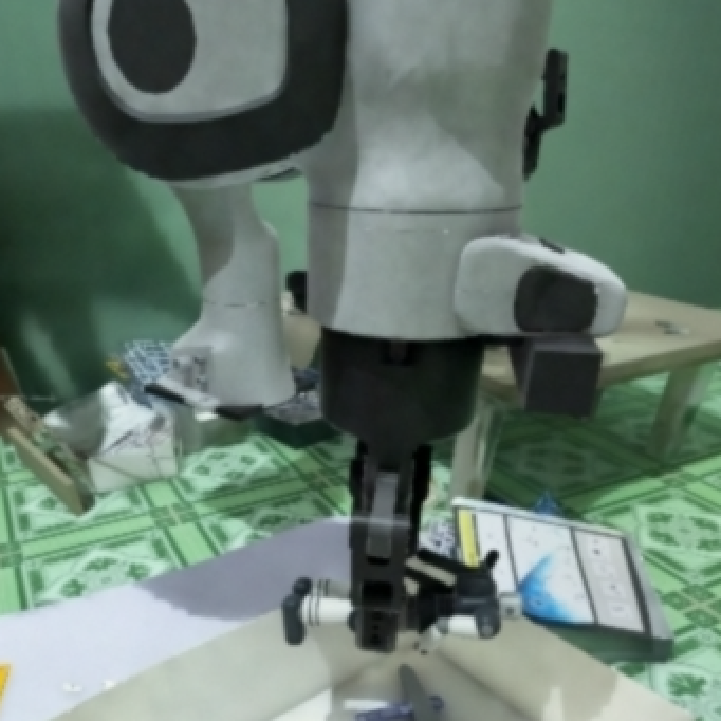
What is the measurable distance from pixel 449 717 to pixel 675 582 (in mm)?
729

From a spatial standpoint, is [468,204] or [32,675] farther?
[32,675]

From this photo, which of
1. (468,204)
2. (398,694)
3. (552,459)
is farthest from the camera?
(552,459)

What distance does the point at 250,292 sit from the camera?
923mm

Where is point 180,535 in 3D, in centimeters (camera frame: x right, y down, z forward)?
(-31.5, 31.1, 109.8)

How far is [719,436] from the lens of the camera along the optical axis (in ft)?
5.045

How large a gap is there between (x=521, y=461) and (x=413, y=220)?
120.9cm

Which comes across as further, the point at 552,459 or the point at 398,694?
the point at 552,459

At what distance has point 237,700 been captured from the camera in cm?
38.6

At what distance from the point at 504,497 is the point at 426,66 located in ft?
3.577

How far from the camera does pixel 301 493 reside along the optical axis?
125.4 centimetres

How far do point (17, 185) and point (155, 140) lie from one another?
1376mm

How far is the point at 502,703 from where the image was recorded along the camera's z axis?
42.8 centimetres

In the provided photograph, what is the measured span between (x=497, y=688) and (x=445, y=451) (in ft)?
3.331

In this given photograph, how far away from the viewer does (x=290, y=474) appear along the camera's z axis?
4.365ft

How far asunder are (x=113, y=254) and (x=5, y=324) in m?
0.286

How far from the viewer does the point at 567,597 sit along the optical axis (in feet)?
2.748

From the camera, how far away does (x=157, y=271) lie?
1631 mm

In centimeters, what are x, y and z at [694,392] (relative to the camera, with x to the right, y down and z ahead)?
(62.9, 8.7, 136.0)

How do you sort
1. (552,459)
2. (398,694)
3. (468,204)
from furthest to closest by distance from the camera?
(552,459) > (398,694) > (468,204)

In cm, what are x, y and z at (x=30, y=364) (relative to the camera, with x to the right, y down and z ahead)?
(-76.9, 2.7, 153.1)

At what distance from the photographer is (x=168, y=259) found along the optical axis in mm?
1637
